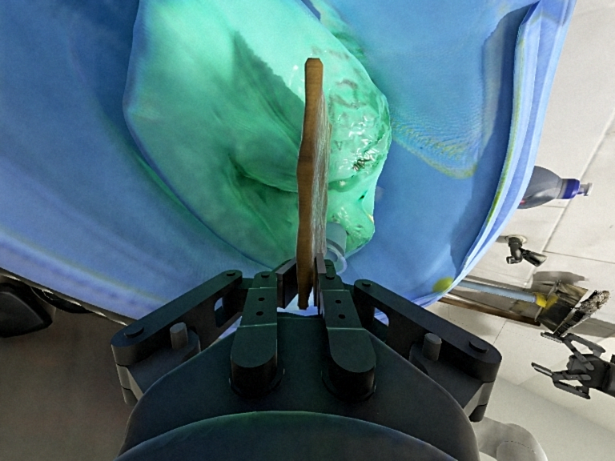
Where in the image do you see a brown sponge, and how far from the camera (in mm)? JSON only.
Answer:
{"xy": [315, 177], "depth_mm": 120}

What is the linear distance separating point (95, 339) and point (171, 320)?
989 millimetres

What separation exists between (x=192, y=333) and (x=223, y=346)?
0.073ft

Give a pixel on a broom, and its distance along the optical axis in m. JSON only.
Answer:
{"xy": [553, 318], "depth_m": 0.626}

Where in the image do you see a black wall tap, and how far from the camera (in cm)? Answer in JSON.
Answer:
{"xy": [514, 246], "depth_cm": 51.5}

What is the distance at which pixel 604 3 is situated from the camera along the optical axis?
230 mm

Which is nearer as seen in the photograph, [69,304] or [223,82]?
[223,82]

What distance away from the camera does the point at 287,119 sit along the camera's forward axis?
209 mm

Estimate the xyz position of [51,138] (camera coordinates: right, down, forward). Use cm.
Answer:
(-12.0, -4.3, 9.8)

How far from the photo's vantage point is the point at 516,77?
0.140 metres

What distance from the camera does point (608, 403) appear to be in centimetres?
97.6

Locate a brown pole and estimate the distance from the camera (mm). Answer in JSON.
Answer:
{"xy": [484, 309], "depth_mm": 817}

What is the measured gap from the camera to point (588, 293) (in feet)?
1.783

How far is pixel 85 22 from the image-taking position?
126 millimetres

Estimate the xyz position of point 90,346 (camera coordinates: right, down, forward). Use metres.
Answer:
(-0.698, 0.374, 0.673)

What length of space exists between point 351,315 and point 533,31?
0.194m

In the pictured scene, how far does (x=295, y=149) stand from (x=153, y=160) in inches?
4.80

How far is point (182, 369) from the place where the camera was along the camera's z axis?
0.194 feet

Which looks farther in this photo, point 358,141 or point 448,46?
point 358,141

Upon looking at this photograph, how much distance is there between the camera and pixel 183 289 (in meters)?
0.137
